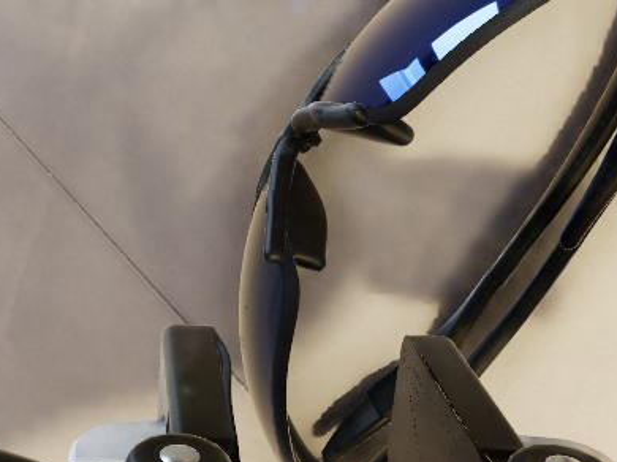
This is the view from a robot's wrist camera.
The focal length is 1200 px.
Give the vertical distance between the gripper's pointing direction and the black sunglasses at pixel (274, 249) in the hand-mounted camera view. Answer in centimetres. Use signs: + is down. -0.6
How far back from the lens is the black sunglasses at pixel (274, 249)? Answer in centimetres. 21.3
find the forward offset of the spot at (71, 393) from the fingertips along the approach axis
Answer in centimetres. 9.8
My fingers vs the spot at (71, 393): how far apart, left to right? Answer in centimetres. Positive means right. -3.6
